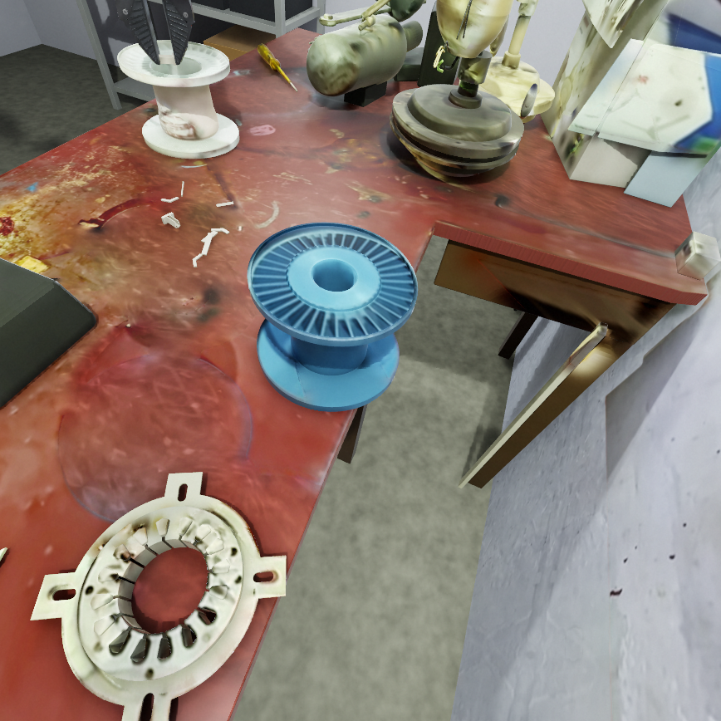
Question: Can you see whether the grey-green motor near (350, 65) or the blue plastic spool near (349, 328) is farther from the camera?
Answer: The grey-green motor.

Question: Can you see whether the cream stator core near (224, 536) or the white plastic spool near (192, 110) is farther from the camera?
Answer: The white plastic spool.

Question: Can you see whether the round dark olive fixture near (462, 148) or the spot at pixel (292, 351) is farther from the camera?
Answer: The round dark olive fixture near (462, 148).

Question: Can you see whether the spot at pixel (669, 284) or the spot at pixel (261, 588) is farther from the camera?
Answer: The spot at pixel (669, 284).

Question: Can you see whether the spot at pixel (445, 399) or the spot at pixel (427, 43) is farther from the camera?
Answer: The spot at pixel (445, 399).

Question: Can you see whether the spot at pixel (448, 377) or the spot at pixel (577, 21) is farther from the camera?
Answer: The spot at pixel (577, 21).

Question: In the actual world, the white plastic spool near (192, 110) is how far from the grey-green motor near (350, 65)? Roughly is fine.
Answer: About 25 cm.

